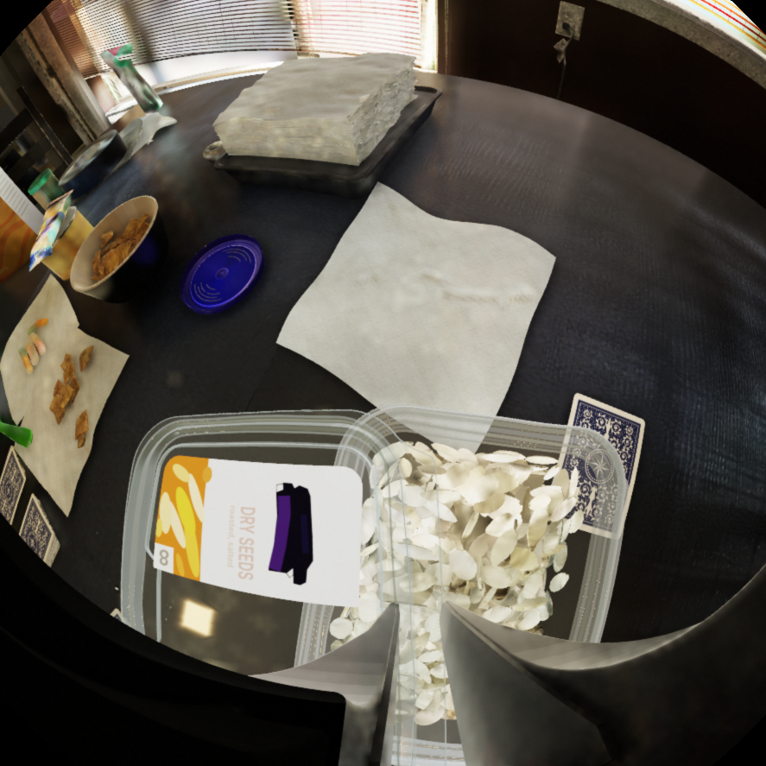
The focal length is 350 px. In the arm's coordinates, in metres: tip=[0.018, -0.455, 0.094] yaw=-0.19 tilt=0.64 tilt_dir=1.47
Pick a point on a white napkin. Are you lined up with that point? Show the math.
White napkin: pixel (446, 307)
Where the gripper would land, going straight down: (416, 581)
Gap right in the image ≈ 0.025 m
Gap up in the image ≈ 0.172 m
Image right, in the arm's axes = (cos(yaw), sin(yaw)) = (cos(-0.19), sin(-0.19)) = (0.982, -0.189)
Image up, in the arm's axes = (-sin(yaw), cos(yaw)) = (0.189, 0.982)
Move = gap right × image right + gap up × image up = 0.025 × (0.982, -0.189) + 0.172 × (0.189, 0.982) = (0.057, 0.164) m
Target = tip + move = (0.018, -0.455) + (0.057, 0.164) = (0.075, -0.291) m
Length of the move = √(0.057² + 0.164²) = 0.174 m
Lined up (within 0.02 m)? 0.174 ≥ 0.02, so no
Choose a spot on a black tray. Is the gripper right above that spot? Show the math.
Black tray: pixel (272, 174)
Where the gripper would land, going straight down: (416, 581)
Gap right in the image ≈ -0.132 m
Gap up in the image ≈ 0.330 m
Image right, in the arm's axes = (cos(yaw), sin(yaw)) = (cos(-0.19), sin(-0.19)) = (0.982, -0.189)
Image up, in the arm's axes = (-sin(yaw), cos(yaw)) = (0.189, 0.982)
Move = gap right × image right + gap up × image up = -0.132 × (0.982, -0.189) + 0.330 × (0.189, 0.982) = (-0.067, 0.349) m
Target = tip + move = (0.018, -0.455) + (-0.067, 0.349) = (-0.049, -0.106) m
Length of the move = √((-0.067)² + 0.349²) = 0.355 m
Lined up (within 0.02 m)? 0.355 ≥ 0.02, so no
